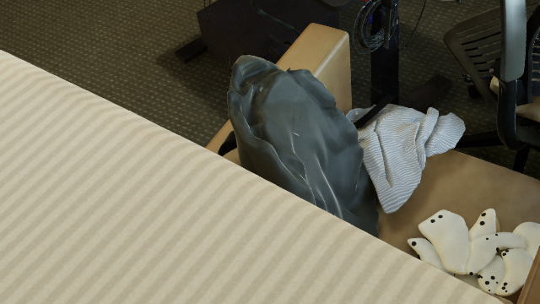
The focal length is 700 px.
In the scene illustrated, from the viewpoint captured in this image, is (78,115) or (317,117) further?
(317,117)

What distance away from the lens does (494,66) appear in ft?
5.021

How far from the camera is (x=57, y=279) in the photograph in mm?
637

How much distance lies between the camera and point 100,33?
2.825 m

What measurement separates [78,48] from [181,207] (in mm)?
2250

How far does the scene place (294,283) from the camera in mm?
611

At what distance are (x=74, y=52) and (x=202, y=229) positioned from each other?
2264 mm

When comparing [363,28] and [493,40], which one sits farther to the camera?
[493,40]

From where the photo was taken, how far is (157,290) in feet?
2.029

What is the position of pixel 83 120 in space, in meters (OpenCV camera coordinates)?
(-0.208, -0.035, 0.780)

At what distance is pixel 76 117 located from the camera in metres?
0.784

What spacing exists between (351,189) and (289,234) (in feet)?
2.926

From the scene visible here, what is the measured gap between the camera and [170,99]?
250.2 cm

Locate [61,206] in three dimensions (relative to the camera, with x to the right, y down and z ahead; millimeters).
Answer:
(-209, 54, 697)

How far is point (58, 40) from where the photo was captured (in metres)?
2.830

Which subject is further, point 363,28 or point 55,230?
point 363,28

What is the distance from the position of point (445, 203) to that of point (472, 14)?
52.25 inches
